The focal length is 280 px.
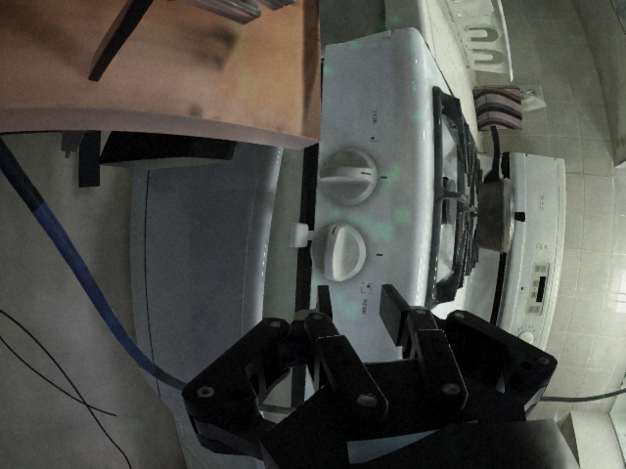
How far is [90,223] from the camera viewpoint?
702 millimetres

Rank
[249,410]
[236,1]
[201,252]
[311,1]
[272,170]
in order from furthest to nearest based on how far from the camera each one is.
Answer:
1. [201,252]
2. [272,170]
3. [311,1]
4. [236,1]
5. [249,410]

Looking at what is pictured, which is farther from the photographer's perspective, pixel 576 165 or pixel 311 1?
pixel 576 165

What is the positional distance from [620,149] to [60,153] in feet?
5.301

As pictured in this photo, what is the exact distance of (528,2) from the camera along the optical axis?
536 mm

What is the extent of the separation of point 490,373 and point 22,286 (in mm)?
1049

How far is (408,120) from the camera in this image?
24.3cm

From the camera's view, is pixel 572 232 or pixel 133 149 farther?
pixel 572 232

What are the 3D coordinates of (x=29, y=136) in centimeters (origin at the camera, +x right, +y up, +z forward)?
(-84.7, 29.4, 49.8)

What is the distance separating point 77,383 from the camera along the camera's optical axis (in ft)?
2.092

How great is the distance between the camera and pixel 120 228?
78.8 centimetres

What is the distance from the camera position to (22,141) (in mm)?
482

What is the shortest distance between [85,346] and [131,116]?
1004 millimetres

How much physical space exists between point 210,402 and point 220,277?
34.9 cm

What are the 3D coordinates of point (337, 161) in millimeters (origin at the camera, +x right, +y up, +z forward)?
(24, 69, 262)

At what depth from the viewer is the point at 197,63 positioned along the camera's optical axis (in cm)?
10.7

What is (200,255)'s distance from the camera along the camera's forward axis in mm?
435
